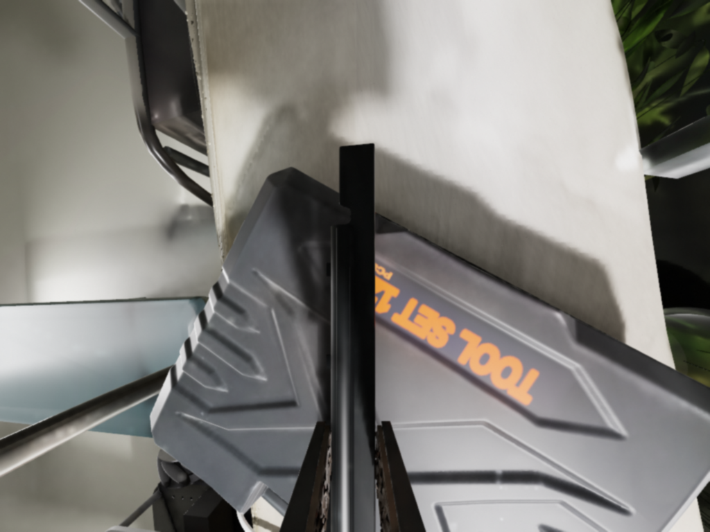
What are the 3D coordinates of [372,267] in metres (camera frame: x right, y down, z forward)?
(0.008, 0.001, 0.107)

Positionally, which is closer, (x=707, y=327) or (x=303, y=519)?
(x=303, y=519)

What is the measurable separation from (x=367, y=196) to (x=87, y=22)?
173.6cm

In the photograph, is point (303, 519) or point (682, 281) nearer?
point (303, 519)

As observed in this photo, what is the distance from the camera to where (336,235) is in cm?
10.7

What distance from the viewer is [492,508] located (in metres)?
0.142

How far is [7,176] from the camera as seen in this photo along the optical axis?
1.125 metres

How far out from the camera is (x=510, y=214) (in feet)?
0.677

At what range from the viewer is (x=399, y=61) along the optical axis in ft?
0.741

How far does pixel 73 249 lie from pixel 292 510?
1.518 m

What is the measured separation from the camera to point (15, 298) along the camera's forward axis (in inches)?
43.75

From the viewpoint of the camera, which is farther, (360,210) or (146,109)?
(146,109)

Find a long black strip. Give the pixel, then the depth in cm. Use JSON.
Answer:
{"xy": [349, 423], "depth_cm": 10.7}

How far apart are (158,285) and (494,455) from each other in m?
1.151

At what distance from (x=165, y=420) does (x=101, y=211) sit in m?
1.252

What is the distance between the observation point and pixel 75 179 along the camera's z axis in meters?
1.035

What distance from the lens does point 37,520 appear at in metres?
1.079

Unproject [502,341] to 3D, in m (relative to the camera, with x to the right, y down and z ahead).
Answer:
(0.083, 0.042, 0.140)
